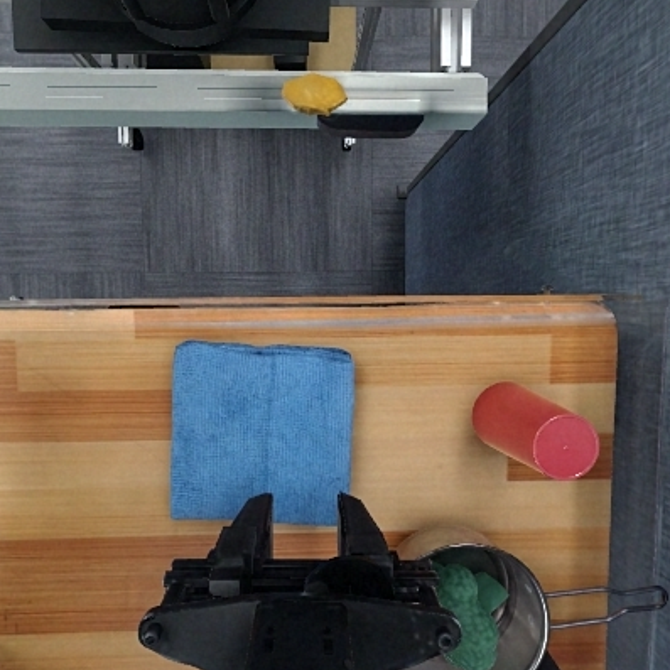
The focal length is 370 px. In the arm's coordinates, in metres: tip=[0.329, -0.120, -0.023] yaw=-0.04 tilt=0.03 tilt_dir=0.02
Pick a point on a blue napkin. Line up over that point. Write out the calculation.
Blue napkin: pixel (259, 436)
Where the gripper would land: (304, 478)
Error right in the image ≈ -0.026 m
Error up in the image ≈ 0.026 m
Image right, in the arm's axes = (cos(yaw), sin(yaw)) = (cos(-0.04), sin(-0.04)) = (0.999, -0.040)
Image up, in the arm's axes = (-sin(yaw), cos(yaw)) = (0.040, 0.999)
Move = error right × image right + error up × image up = -0.026 × (0.999, -0.040) + 0.026 × (0.040, 0.999) = (-0.025, 0.027) m
Target = tip + move = (0.329, -0.120) + (-0.025, 0.027) = (0.304, -0.093) m
Length of the move = √((-0.025)² + 0.027²) = 0.037 m
Already lined up (within 0.02 m)? 0.037 ≥ 0.02, so no
